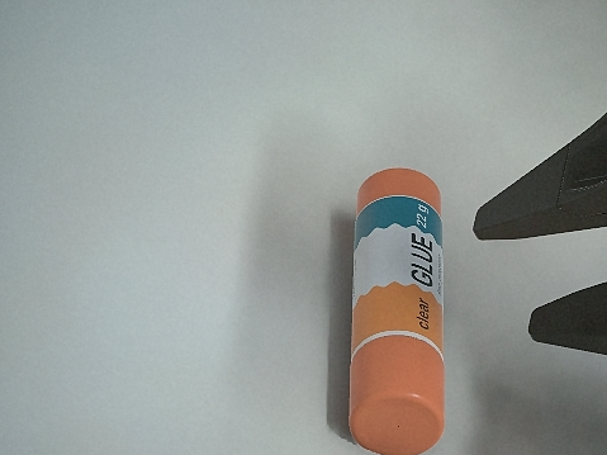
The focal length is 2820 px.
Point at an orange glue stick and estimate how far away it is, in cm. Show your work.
Pixel: (408, 218)
Opposite edges: (353, 264), (443, 264)
Size in pixels = 443 − 353 = 90 px
Physical size ≈ 2.8 cm
Distance from the camera = focal length × physical size ÷ size in pixels = 2820 × 2.8 ÷ 90 = 87.7 cm
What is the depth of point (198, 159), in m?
0.906
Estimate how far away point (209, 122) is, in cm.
92.2
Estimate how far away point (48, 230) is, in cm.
84.9
